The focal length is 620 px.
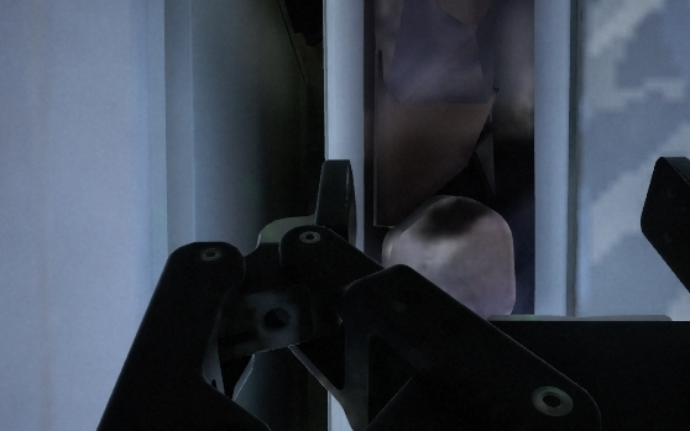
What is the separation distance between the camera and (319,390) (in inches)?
45.36

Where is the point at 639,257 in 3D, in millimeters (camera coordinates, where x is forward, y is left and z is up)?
(224, -105, -15)

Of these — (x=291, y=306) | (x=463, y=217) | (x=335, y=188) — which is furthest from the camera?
(x=463, y=217)

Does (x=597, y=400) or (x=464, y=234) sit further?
(x=464, y=234)

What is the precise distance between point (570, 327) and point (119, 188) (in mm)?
173

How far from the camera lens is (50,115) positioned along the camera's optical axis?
222 millimetres

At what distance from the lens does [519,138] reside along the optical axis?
0.701ft

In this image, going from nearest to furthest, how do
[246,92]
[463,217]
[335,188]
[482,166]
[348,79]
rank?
[335,188] → [463,217] → [482,166] → [348,79] → [246,92]

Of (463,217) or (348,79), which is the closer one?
(463,217)

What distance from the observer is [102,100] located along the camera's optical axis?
0.728 feet

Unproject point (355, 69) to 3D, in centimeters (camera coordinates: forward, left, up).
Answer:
(22.4, -0.4, 5.2)

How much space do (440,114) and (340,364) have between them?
4.33 inches

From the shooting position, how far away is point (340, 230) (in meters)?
0.128

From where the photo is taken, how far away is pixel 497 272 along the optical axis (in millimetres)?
181

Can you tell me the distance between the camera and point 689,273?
0.470 feet

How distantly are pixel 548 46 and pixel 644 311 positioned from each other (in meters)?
0.101

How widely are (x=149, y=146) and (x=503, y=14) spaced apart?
5.26 inches

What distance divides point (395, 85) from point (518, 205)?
0.194 ft

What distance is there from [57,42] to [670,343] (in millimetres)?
214

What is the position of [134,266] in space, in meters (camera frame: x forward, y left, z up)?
(0.224, 0.077, -0.019)

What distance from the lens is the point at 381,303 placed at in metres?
0.095

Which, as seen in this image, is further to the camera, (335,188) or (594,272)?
(594,272)

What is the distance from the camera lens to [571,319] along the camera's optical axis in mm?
103
